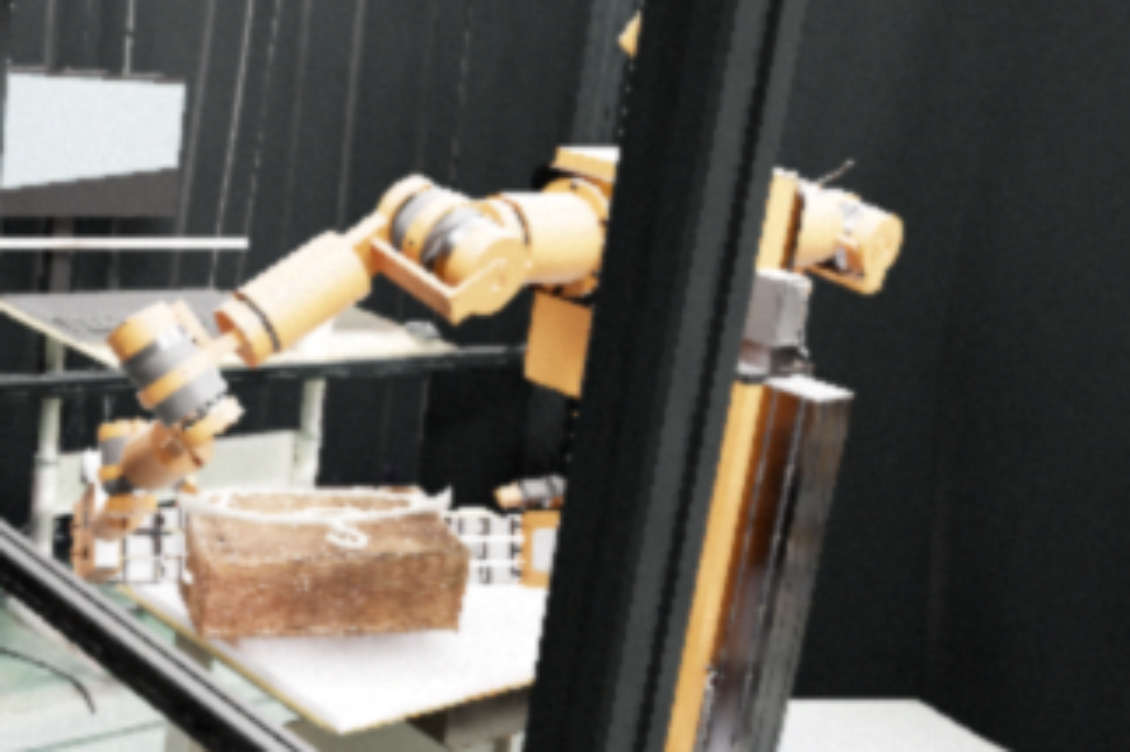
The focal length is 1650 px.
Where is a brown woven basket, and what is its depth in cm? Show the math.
Location: (232, 554)
Edges: (320, 524), (320, 635)
Apparent span = 635 - 524 = 111 px
Physical span ~ 16.3 cm
Distance = focal length * physical span / apparent span = 1650 * 16.3 / 111 = 242.3 cm
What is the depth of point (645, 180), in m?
0.947
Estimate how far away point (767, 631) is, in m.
2.030
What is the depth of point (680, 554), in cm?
100.8
